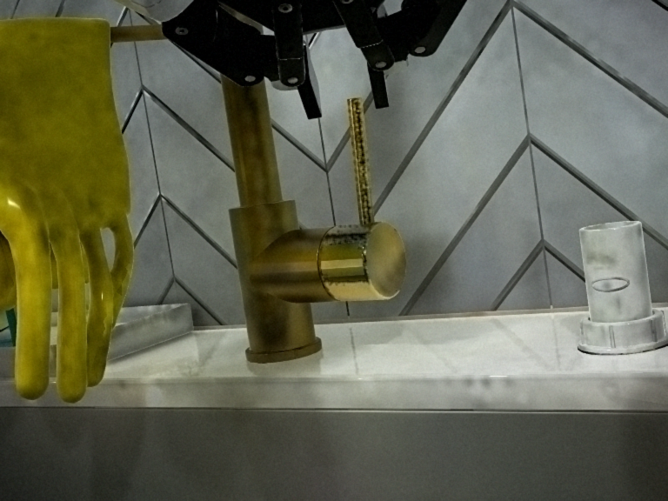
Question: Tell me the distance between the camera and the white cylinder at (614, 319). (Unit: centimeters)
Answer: 46

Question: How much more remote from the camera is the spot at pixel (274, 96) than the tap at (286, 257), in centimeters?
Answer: 12

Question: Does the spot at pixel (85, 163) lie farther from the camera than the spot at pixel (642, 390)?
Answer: yes

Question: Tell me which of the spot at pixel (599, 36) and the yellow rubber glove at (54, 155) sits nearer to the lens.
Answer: yellow rubber glove at (54, 155)

